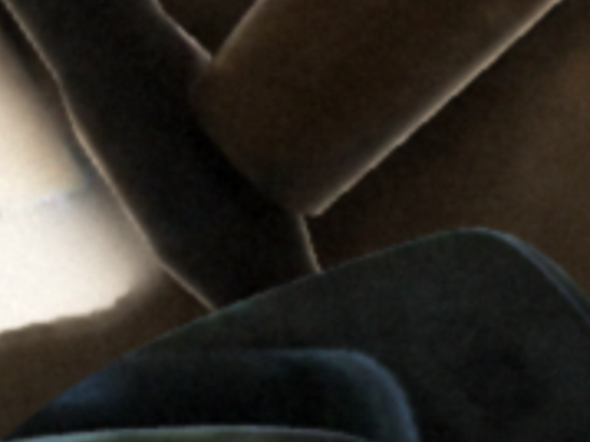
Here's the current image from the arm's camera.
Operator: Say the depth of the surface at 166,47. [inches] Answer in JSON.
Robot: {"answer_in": 10.0}
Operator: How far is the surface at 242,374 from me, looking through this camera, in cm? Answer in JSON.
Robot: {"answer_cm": 22.7}
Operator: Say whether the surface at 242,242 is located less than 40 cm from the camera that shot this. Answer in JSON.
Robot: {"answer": true}
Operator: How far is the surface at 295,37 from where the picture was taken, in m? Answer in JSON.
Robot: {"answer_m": 0.238}
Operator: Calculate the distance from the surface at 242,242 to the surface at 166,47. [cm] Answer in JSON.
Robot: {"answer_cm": 2.9}
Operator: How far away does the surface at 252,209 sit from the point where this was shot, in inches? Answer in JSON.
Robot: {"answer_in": 9.8}
